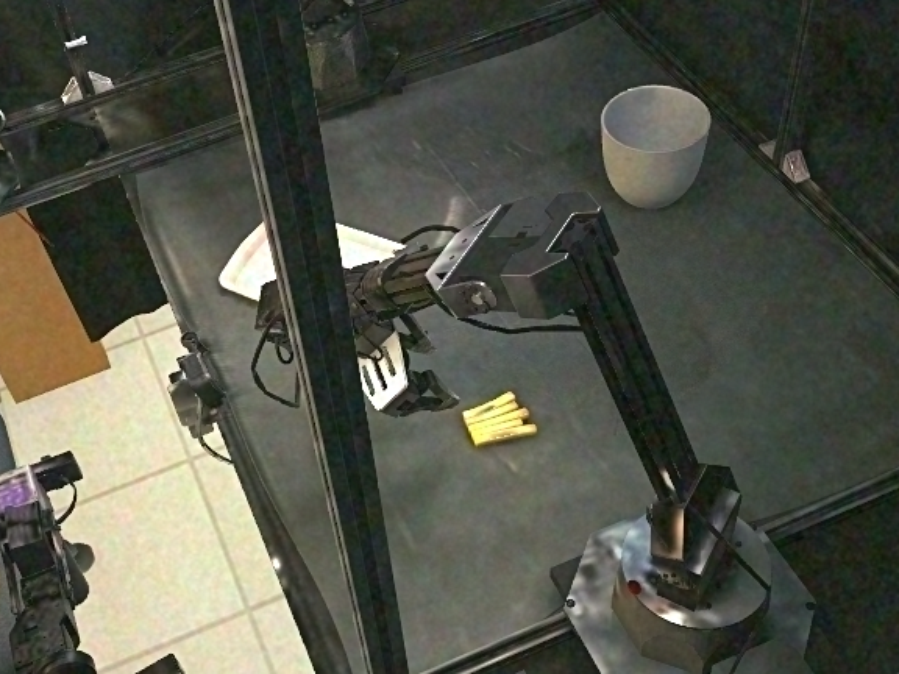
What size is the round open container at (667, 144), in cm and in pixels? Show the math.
True size ≈ 14.7 cm
Edge pixels: (656, 86), (656, 208)
Apparent size = 208 - 86 = 122 px
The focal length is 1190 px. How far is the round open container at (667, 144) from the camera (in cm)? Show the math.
Distance from the camera = focal length · true size / apparent size = 1190 · 14.7 / 122 = 143.4 cm
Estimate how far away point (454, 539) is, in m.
1.185
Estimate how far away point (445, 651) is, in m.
1.109
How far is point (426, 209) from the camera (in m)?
1.499
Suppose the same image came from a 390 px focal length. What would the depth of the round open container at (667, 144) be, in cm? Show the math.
Distance from the camera = focal length · true size / apparent size = 390 · 14.7 / 122 = 47.0 cm
